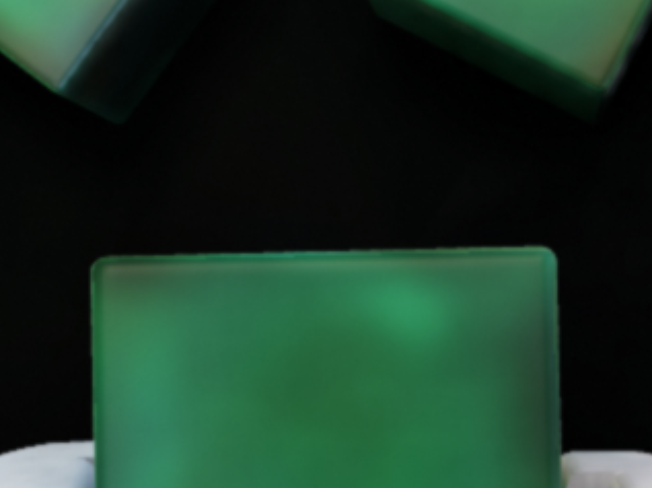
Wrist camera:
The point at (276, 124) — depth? around 150mm
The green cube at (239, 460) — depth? around 79mm
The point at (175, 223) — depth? around 150mm
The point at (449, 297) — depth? around 79mm
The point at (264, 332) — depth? around 79mm
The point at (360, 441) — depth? around 79mm
